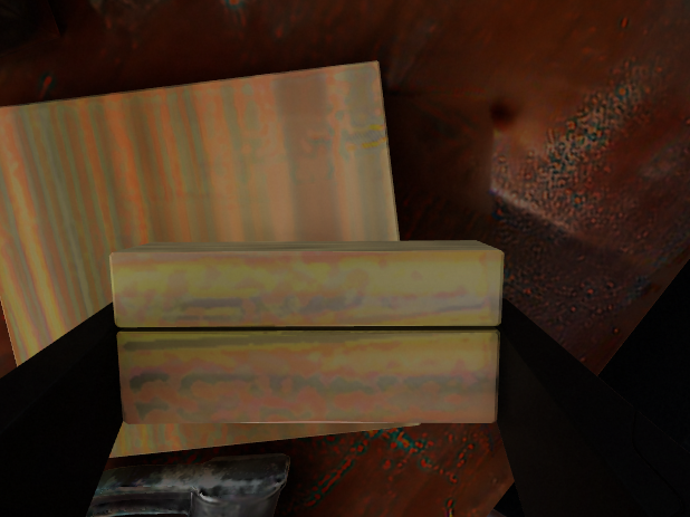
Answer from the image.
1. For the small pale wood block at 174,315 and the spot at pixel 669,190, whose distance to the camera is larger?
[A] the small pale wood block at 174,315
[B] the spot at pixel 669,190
B
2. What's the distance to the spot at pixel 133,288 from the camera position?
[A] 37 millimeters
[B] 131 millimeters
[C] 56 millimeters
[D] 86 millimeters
D
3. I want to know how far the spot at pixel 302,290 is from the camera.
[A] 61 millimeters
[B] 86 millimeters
B
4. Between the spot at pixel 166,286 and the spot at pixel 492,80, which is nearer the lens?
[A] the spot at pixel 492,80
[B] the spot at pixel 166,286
B
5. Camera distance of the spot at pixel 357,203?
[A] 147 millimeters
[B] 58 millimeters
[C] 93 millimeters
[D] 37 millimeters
A
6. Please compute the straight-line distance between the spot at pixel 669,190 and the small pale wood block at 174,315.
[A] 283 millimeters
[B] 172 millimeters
B
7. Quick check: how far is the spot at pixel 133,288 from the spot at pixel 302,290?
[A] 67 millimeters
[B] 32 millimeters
B
